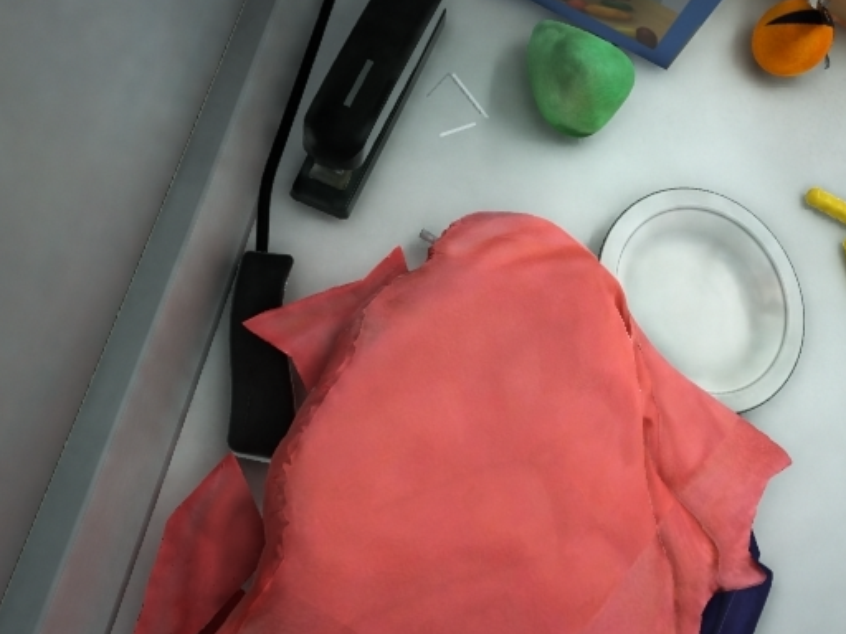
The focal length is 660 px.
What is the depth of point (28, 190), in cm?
16.1
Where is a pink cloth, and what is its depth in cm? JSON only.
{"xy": [461, 416], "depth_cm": 30.3}
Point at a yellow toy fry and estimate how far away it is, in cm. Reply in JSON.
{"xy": [820, 197], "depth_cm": 49.4}
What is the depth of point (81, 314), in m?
0.21
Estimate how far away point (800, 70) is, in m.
0.51
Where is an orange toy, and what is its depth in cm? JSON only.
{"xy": [800, 25], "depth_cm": 48.9}
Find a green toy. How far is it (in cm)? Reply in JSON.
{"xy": [585, 103], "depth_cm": 41.1}
